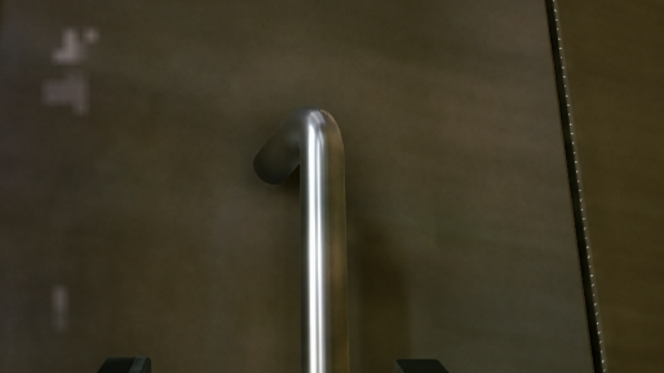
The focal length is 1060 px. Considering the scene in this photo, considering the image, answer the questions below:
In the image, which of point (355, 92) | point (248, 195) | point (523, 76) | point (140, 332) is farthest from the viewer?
point (523, 76)

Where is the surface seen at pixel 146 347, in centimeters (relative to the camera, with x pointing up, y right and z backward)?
(-2.9, -3.4, -19.1)

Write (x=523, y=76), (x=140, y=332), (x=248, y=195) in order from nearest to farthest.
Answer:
(x=140, y=332)
(x=248, y=195)
(x=523, y=76)

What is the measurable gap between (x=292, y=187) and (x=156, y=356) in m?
0.047

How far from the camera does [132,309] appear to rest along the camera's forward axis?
0.193 meters

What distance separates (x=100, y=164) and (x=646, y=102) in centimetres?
14.3

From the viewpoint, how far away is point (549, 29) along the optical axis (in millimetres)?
275

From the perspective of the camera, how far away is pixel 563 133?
0.855 ft

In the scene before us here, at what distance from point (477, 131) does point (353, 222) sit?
0.043 meters

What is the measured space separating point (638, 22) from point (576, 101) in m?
0.038

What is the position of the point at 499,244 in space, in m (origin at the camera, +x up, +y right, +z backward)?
(-0.013, 0.036, -0.234)

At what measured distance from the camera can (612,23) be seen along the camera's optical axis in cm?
28.0

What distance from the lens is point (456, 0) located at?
0.261m

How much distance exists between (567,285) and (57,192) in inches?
4.43

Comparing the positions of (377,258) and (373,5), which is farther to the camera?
(373,5)

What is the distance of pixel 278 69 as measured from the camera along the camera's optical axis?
23.0 centimetres

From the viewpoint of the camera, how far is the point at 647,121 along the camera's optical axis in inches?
10.61

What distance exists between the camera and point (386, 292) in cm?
21.7

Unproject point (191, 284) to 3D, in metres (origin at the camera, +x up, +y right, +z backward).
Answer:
(-0.019, -0.026, -0.200)

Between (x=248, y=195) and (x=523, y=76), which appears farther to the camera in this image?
(x=523, y=76)

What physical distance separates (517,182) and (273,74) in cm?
6.1

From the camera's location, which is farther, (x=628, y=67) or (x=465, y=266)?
(x=628, y=67)

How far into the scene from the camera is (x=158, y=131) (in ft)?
0.692
